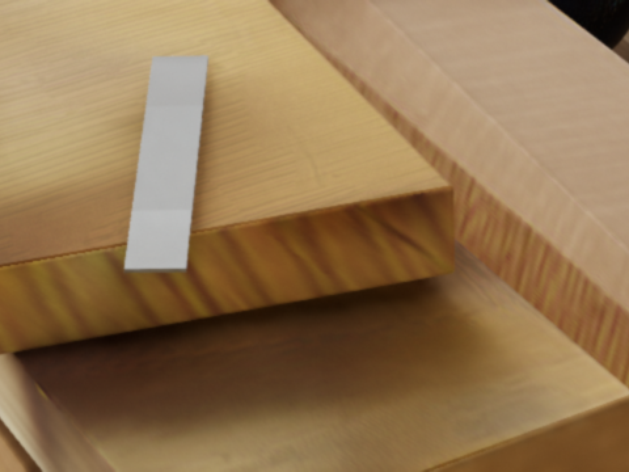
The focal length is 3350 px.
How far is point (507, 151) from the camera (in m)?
1.909
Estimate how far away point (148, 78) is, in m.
1.339
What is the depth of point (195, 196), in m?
1.259
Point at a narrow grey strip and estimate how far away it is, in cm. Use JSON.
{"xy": [160, 252], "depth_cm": 122.0}
